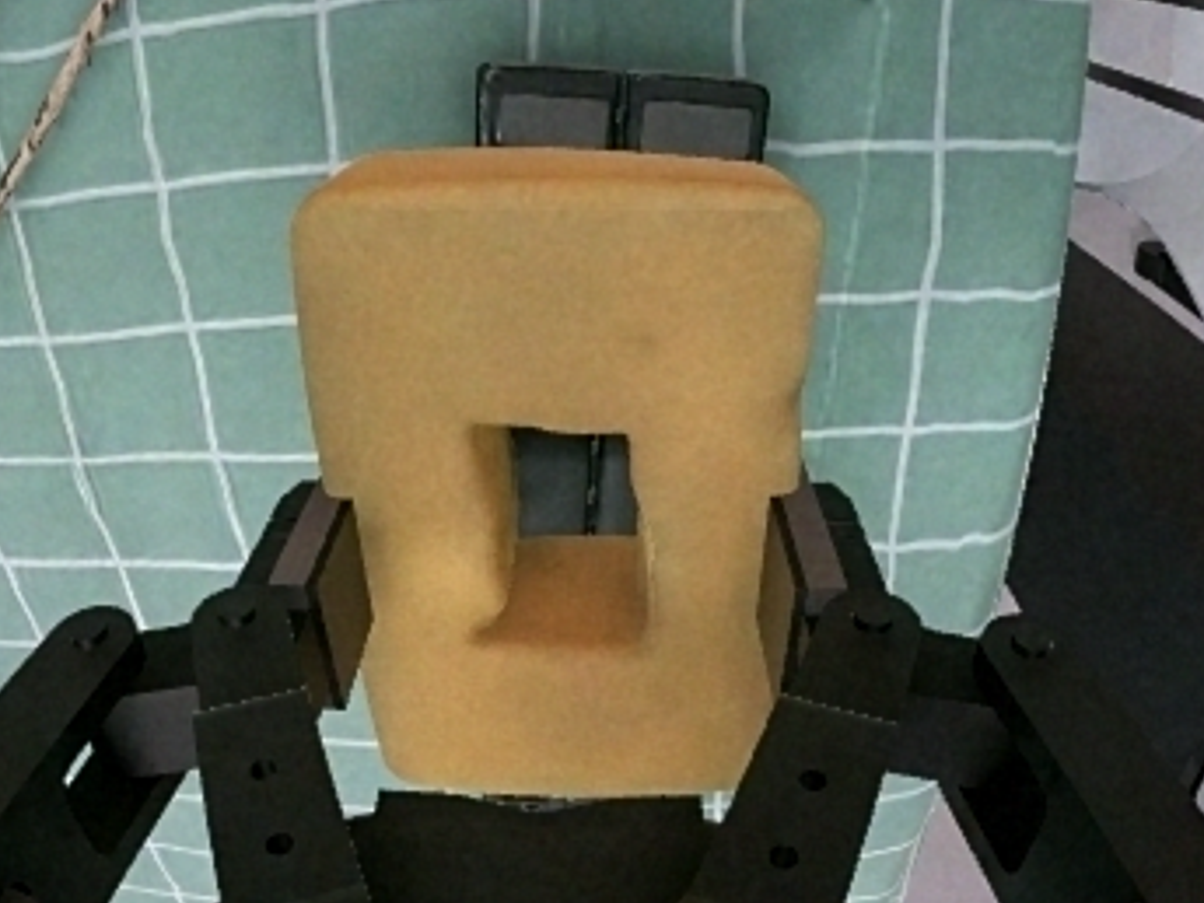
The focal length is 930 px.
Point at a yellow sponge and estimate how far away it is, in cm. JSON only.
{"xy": [610, 631], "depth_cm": 14.4}
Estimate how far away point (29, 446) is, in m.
0.237
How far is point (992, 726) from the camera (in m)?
0.096
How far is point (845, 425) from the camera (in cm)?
23.7
